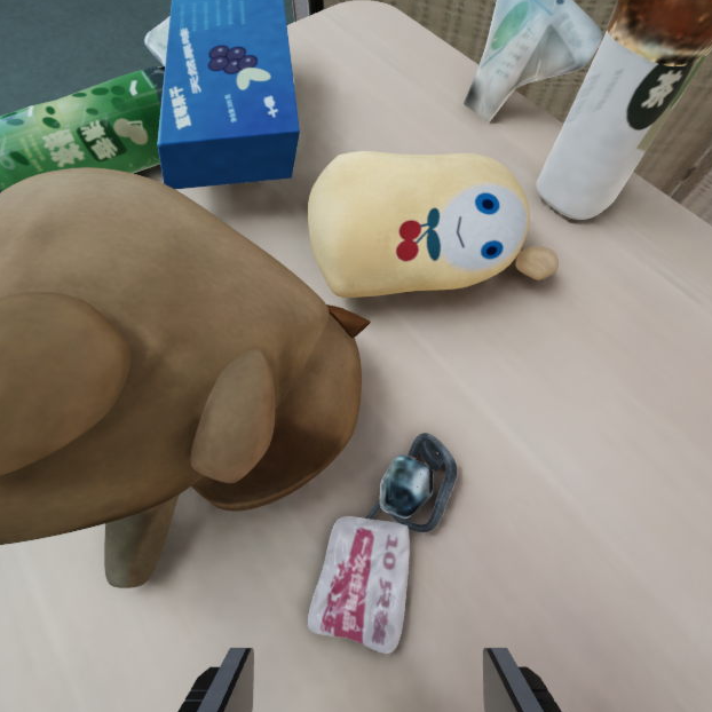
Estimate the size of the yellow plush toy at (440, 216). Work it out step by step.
Real span ≈ 15.4 cm
Endpoints: (309, 228), (528, 209)
Span in pixels = √((528 − 309)² + (228 − 209)²) = 220 px
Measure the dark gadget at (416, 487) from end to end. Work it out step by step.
Real span ≈ 5.6 cm
Endpoints: (401, 524), (437, 438)
Span in pixels = √((437 − 401)² + (524 − 438)²) = 93 px
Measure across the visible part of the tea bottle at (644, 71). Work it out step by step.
Real span ≈ 6.3 cm
Endpoints: (601, 42), (681, 96)
Span in pixels = √((681 − 601)² + (96 − 42)²) = 97 px
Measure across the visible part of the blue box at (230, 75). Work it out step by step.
Real span ≈ 9.3 cm
Endpoints: (164, 73), (293, 78)
Span in pixels = √((293 − 164)² + (78 − 73)²) = 129 px
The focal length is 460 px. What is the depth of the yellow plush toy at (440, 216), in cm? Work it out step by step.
Distance = focal length × real span / span in pixels = 460 × 15.4 / 220 = 32.2 cm
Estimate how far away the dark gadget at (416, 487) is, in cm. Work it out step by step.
Distance = focal length × real span / span in pixels = 460 × 5.6 / 93 = 27.7 cm
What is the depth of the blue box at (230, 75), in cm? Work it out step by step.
Distance = focal length × real span / span in pixels = 460 × 9.3 / 129 = 33.2 cm
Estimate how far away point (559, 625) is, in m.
0.26
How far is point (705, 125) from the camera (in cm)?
102.5
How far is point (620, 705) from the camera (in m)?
0.24
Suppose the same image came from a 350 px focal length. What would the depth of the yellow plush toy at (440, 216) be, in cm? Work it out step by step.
Distance = focal length × real span / span in pixels = 350 × 15.4 / 220 = 24.5 cm
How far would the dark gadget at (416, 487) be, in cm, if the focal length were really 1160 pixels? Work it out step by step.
Distance = focal length × real span / span in pixels = 1160 × 5.6 / 93 = 69.8 cm
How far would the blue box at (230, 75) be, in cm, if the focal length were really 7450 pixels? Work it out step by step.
Distance = focal length × real span / span in pixels = 7450 × 9.3 / 129 = 537.1 cm
